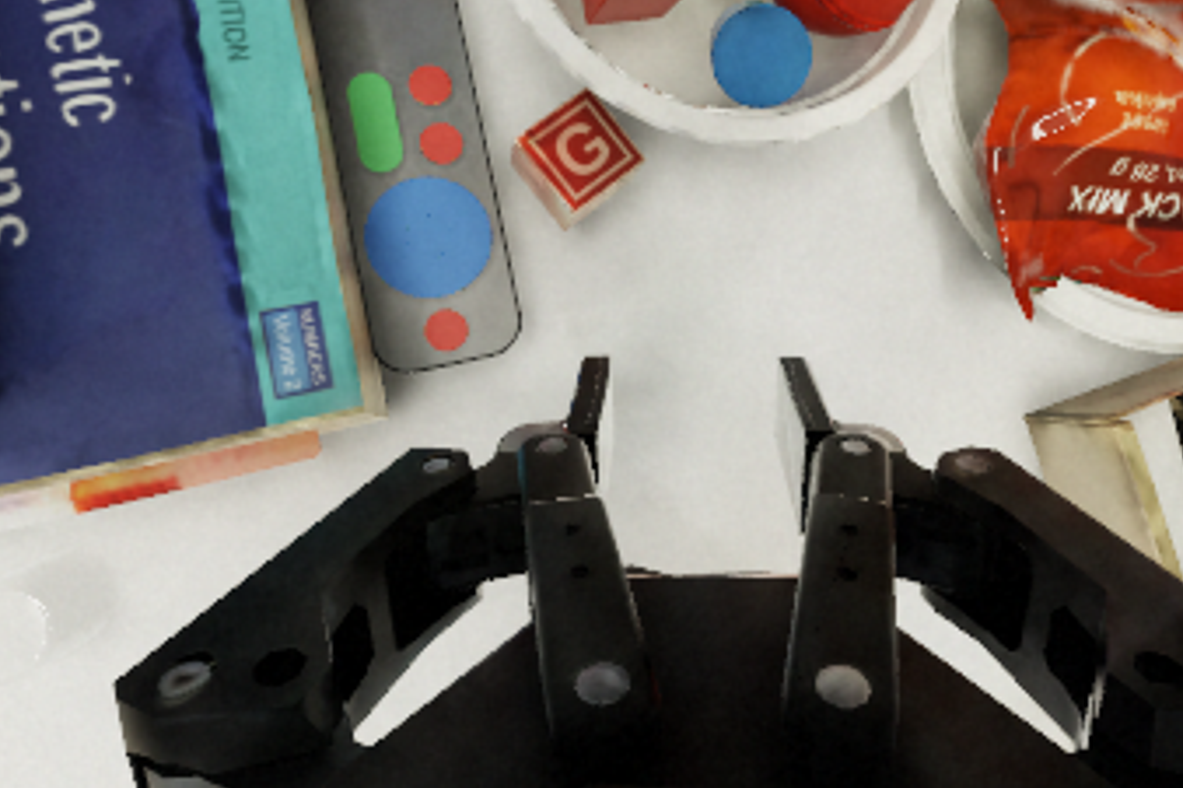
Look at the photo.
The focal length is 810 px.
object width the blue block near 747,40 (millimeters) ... 29
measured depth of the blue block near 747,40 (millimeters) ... 236
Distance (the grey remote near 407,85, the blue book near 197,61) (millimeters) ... 62
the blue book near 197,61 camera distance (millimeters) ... 216
